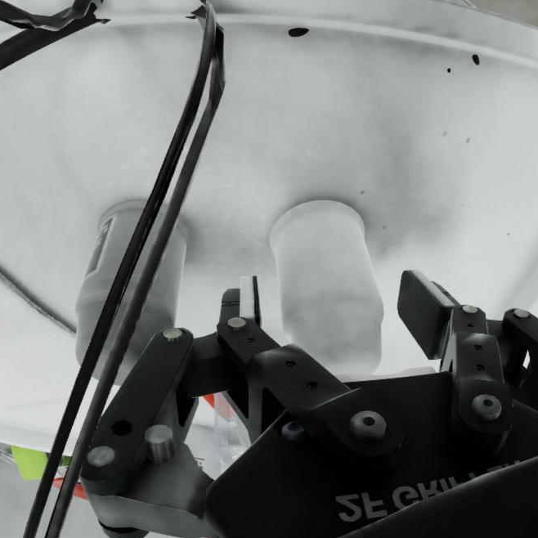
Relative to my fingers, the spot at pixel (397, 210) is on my right.
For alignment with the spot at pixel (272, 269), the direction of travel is left.
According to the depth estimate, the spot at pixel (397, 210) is seven inches from the camera.
